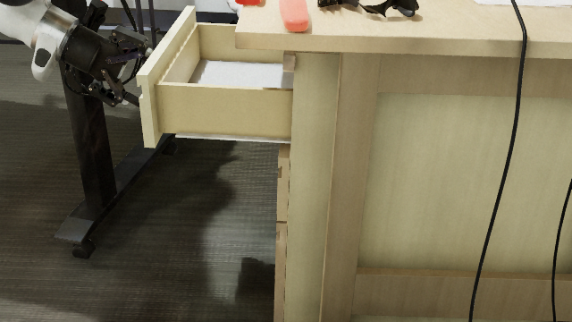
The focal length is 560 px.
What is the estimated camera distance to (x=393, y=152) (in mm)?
950

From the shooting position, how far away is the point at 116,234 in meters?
1.589

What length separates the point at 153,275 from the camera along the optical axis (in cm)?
145.3

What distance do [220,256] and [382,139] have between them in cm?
73.6

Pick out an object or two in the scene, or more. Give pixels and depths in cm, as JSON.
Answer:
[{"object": "drawer", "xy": [289, 60], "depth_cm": 86.6}]

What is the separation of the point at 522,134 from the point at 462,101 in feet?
0.392

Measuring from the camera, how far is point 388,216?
102.0 cm

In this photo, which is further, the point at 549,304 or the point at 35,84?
the point at 35,84

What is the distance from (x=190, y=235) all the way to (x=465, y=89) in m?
0.974

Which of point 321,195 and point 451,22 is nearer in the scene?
point 451,22

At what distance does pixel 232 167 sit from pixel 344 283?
935 mm

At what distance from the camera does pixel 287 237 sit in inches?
41.79

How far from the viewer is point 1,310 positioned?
4.387 ft

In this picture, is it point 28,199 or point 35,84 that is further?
point 35,84

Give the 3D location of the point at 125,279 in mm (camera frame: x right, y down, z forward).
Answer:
(-410, 302, 1437)

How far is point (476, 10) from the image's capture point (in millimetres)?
895

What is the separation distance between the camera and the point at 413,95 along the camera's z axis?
89.4 cm

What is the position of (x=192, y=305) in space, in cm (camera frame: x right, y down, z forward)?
(-22.7, 35.1, 136.7)
